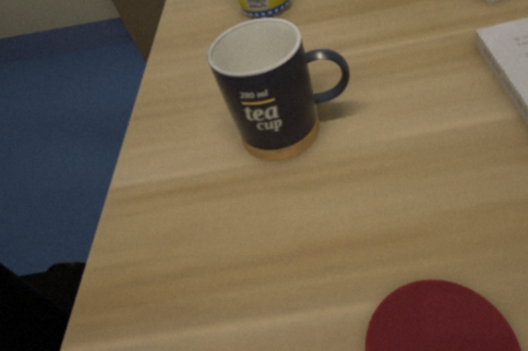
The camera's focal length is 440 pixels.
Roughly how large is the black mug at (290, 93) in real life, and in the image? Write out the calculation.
True span ≈ 12.0 cm
Edges: (258, 18), (312, 143)
Span in pixels = √((312 − 258)² + (143 − 18)²) = 136 px
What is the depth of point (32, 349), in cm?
54.5
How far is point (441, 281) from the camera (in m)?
0.293
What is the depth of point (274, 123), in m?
0.365
